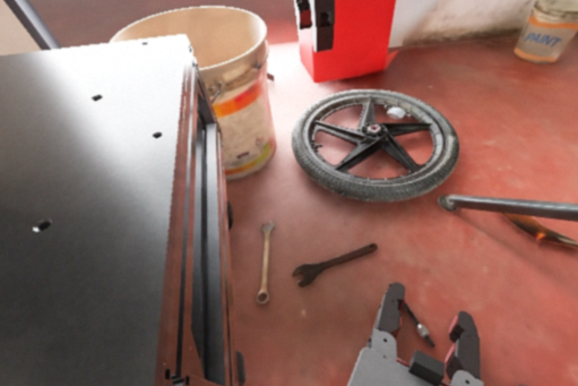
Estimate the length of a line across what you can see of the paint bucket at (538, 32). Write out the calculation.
Real span ≈ 19.1 cm
Edge pixels: (531, 12), (571, 40)
Apparent span = √((571 − 531)² + (40 − 12)²) = 49 px
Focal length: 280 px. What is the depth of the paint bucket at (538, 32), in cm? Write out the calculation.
Distance = focal length × real span / apparent span = 280 × 19.1 / 49 = 109.1 cm
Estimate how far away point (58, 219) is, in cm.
22.2
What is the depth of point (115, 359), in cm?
16.0
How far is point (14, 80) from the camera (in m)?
0.357
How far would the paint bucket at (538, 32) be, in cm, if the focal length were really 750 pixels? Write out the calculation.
Distance = focal length × real span / apparent span = 750 × 19.1 / 49 = 292.3 cm
